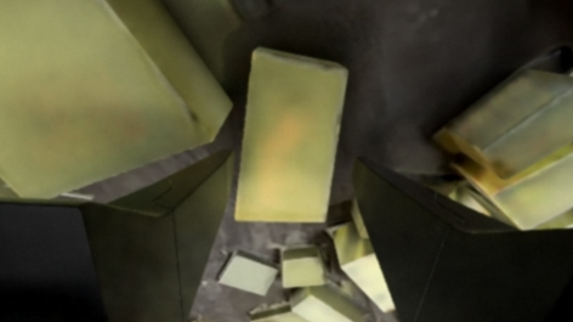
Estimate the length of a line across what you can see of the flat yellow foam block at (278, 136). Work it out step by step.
Physical size ≈ 3.5 cm
Endpoints: (243, 133), (337, 143)
Apparent size = √((337 − 243)² + (143 − 133)²) = 95 px
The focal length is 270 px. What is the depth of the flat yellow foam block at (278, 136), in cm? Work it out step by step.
Depth = focal length × physical size / apparent size = 270 × 3.5 / 95 = 9.9 cm
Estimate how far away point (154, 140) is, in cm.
7.5
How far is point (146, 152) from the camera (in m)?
0.08
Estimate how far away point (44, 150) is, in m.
0.08
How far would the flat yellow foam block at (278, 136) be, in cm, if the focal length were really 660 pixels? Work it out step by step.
Depth = focal length × physical size / apparent size = 660 × 3.5 / 95 = 24.3 cm
